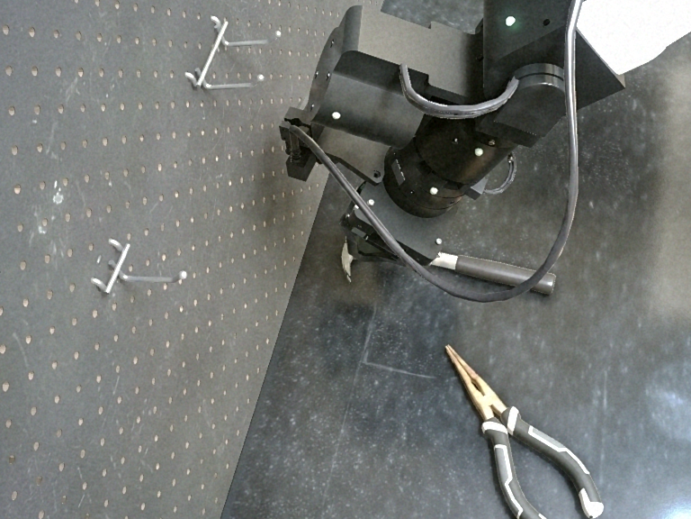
Please report the distance between the lens and point x=304, y=146. A rough figure will do. -> Roughly 61 centimetres.
Please report the distance between the lens and the hammer @ x=485, y=271. A rough figure will do. -> Roughly 73 centimetres.
Please report the distance between the lens and point x=372, y=41. A rough figure will do. -> Roughly 51 centimetres.
Please report the distance between the lens and point x=103, y=315. A rough figure will do. -> Roughly 50 centimetres.
Please report the distance between the lens and point x=565, y=174. A rough figure will do. -> Roughly 80 centimetres.
Please report the distance between the lens and point x=260, y=269. A rough figure will do. -> Roughly 68 centimetres.
If I'm looking through this camera, how far away is point x=194, y=396? A rough figure will do. -> Point x=194, y=396 sits about 60 centimetres away.
How far do you reckon point x=450, y=165 is from the hammer @ x=485, y=271? A rough figure will do. -> Just about 19 centimetres.
